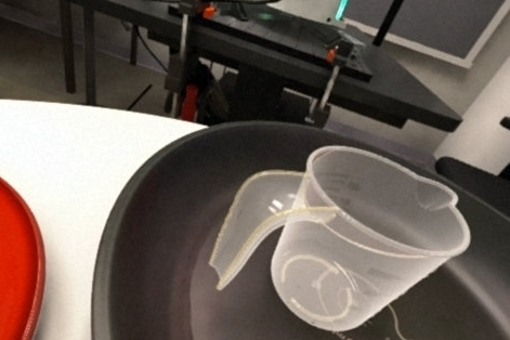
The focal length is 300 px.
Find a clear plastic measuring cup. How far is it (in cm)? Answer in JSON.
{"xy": [364, 220], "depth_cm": 20.2}
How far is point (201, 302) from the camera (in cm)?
17.0
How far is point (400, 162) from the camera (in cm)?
28.6
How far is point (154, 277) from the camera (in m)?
0.158
